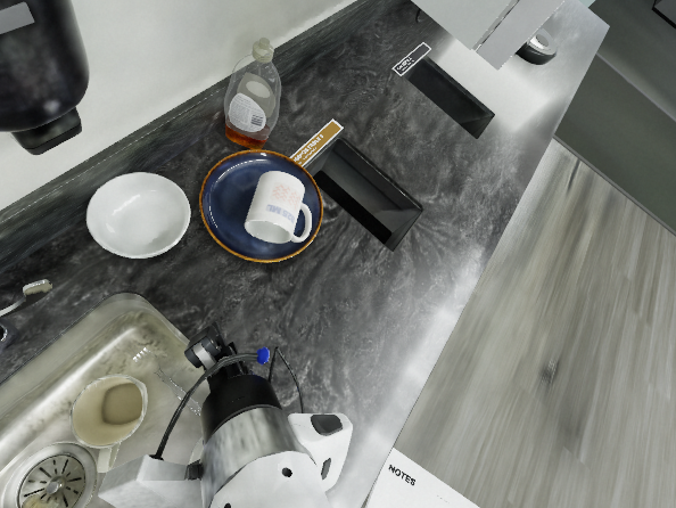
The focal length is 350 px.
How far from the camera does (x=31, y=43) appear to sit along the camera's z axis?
18.4 cm

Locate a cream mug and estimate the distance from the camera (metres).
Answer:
[125,407], 0.579 metres

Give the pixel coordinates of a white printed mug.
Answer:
(265, 216)

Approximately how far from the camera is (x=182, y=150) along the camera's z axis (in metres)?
0.608

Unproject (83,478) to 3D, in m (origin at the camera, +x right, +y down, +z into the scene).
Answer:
(-0.399, 0.347, 0.548)

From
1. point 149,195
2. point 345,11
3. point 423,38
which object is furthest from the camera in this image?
point 423,38

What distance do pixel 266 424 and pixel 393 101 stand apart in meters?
0.791

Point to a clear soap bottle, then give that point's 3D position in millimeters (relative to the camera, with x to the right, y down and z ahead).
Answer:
(258, 98), at (-130, -256, 539)

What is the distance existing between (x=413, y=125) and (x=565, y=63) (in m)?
0.808

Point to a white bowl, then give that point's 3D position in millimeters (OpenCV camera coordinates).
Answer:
[151,215], at (-306, -65, 547)

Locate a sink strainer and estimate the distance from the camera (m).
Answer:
(67, 480), 0.551 m

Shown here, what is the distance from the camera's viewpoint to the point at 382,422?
58.7 cm

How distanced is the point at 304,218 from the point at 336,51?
48.9 centimetres

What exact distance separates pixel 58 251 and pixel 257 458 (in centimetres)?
45.2

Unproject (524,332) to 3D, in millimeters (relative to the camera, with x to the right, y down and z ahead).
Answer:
(950, 387, 1880)

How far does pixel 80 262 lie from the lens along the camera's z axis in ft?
1.628

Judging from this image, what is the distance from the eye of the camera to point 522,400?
68.51 inches

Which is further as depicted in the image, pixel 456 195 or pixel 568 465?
pixel 568 465

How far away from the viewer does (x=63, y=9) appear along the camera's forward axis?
192 mm

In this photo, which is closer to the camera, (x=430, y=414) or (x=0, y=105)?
(x=0, y=105)

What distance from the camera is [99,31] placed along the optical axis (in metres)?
0.328

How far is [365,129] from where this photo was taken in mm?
786
